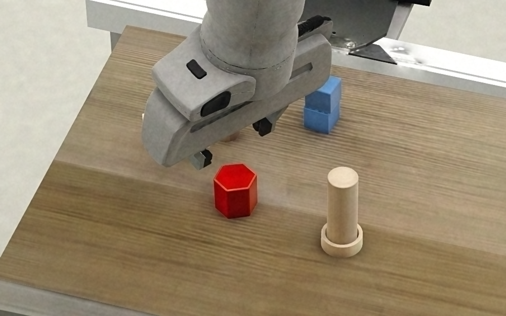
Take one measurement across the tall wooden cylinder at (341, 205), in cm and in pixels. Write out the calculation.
True span ≈ 2.9 cm
Edge pixels: (327, 205), (357, 206)
Apparent span = √((357 − 327)² + (206 − 205)²) = 30 px
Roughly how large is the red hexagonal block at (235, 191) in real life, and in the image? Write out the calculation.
True span ≈ 5.3 cm
Edge pixels: (234, 163), (237, 217)
Apparent span = √((237 − 234)² + (217 − 163)²) = 54 px
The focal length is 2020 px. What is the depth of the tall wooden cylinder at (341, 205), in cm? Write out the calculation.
Depth = focal length × true span ÷ apparent span = 2020 × 2.9 ÷ 30 = 195.3 cm
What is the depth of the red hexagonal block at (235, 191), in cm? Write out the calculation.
Depth = focal length × true span ÷ apparent span = 2020 × 5.3 ÷ 54 = 198.3 cm
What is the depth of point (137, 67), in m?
2.174
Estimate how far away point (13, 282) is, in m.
1.934
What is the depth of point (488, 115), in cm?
210.5
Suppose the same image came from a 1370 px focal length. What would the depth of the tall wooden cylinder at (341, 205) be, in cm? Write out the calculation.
Depth = focal length × true span ÷ apparent span = 1370 × 2.9 ÷ 30 = 132.4 cm
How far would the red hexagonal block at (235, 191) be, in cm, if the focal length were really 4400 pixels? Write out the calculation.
Depth = focal length × true span ÷ apparent span = 4400 × 5.3 ÷ 54 = 431.9 cm
